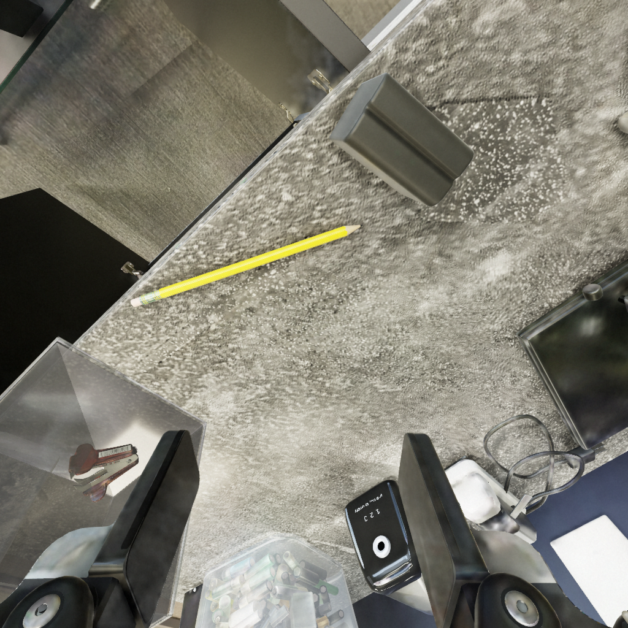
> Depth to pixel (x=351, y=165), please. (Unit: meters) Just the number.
0.242
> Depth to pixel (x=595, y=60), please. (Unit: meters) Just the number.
0.233
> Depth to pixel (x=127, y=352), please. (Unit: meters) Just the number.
0.287
